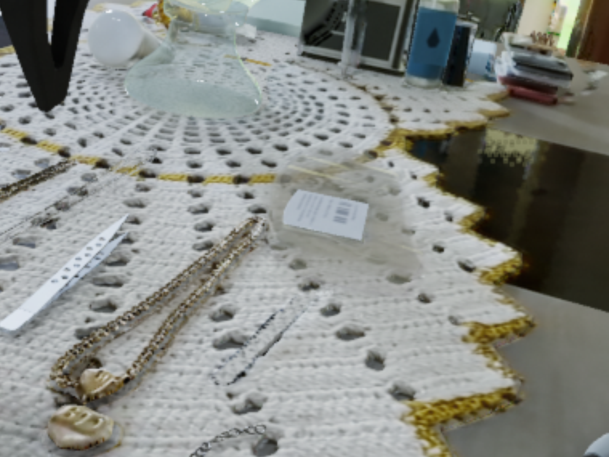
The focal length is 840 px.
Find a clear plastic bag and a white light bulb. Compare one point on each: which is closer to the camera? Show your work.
Clear plastic bag: at (345, 244), depth ≈ 56.7 cm
White light bulb: at (119, 47), depth ≈ 88.6 cm
Comparison: 56.7 < 88.6
Closer to the camera: clear plastic bag
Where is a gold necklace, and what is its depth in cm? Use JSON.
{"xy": [101, 380], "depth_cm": 37.5}
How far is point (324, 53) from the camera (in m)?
1.113
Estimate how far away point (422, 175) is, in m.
0.734
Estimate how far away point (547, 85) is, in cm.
110.1
